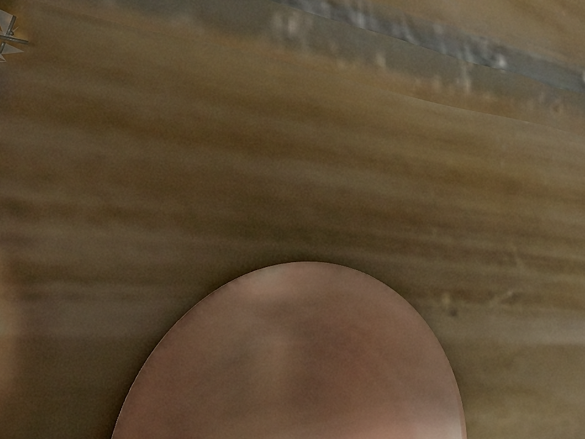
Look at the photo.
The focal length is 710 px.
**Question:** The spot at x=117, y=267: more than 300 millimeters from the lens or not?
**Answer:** No

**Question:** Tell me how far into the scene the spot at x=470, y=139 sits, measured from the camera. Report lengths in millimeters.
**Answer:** 222 millimeters

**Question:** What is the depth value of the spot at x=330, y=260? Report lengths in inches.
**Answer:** 7.5 inches

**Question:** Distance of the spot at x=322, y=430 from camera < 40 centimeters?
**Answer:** Yes

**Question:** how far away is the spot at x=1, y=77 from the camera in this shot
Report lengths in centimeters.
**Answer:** 15.2 centimeters

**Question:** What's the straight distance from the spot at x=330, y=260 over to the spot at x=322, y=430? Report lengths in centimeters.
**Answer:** 4.4 centimeters

